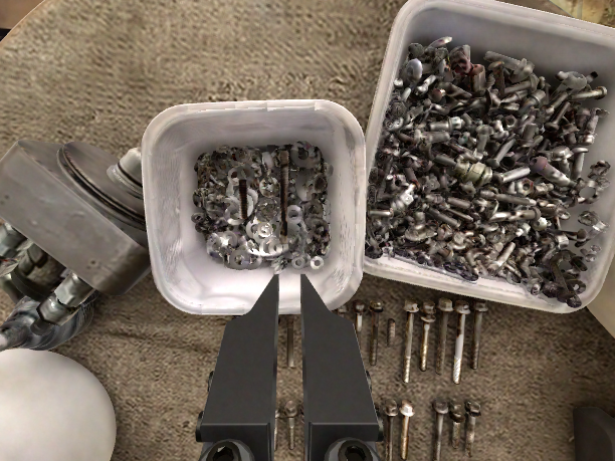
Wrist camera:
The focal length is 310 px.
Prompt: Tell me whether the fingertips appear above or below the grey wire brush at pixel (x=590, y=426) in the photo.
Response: Above

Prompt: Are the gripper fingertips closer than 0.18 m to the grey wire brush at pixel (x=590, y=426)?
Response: No

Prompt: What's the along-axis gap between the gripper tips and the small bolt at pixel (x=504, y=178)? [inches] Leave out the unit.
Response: 2.8

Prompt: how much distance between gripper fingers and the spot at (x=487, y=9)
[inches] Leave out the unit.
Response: 6.5

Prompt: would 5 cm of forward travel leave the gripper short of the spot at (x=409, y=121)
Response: Yes

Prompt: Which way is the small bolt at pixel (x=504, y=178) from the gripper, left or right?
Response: right

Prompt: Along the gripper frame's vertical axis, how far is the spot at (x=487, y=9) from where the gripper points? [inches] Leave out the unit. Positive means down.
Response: -4.1

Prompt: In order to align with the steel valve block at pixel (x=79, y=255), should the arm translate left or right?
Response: left

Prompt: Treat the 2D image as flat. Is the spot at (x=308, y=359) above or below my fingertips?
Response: Below

